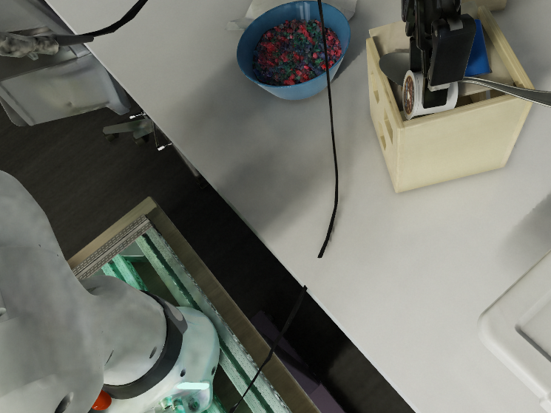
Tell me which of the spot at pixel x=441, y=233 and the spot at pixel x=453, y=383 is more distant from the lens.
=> The spot at pixel x=441, y=233.
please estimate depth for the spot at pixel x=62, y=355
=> 0.283m.
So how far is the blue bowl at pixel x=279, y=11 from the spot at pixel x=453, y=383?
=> 0.592m.
